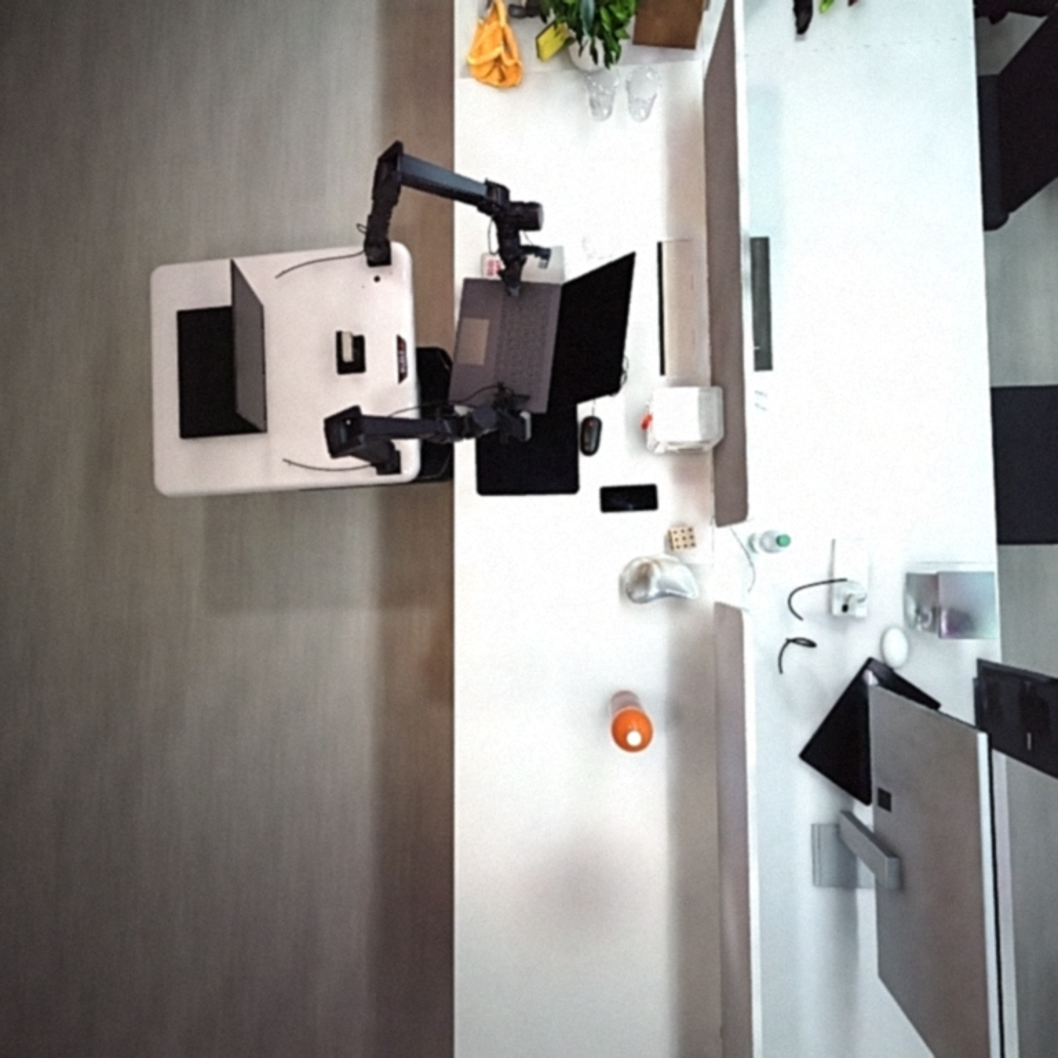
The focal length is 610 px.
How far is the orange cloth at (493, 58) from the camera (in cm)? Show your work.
Physical size ~ 21.3 cm
Opposite edges: (480, 19), (503, 87)
Size in pixels = sqrt((503 - 480)**2 + (87 - 19)**2) = 72 px
Distance from the camera = focal length * physical size / size in pixels = 610 * 21.3 / 72 = 180.5 cm
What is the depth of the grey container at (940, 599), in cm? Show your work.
Physical size ~ 15.5 cm
Opposite edges: (951, 572), (951, 639)
Size in pixels = 639 - 572 = 67 px
Distance from the camera = focal length * physical size / size in pixels = 610 * 15.5 / 67 = 141.1 cm
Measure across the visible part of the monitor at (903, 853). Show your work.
Physical size ~ 68.0 cm
Opposite edges: (897, 693), (911, 1023)
Size in pixels = sqrt((911 - 897)**2 + (1023 - 693)**2) = 330 px
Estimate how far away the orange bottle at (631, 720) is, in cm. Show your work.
Physical size ~ 9.0 cm
Opposite edges: (610, 731), (645, 713)
Size in pixels = sqrt((645 - 610)**2 + (731 - 713)**2) = 39 px
Distance from the camera = focal length * physical size / size in pixels = 610 * 9.0 / 39 = 140.8 cm
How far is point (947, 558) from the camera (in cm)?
156.2
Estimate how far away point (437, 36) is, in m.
2.55
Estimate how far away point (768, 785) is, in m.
1.57
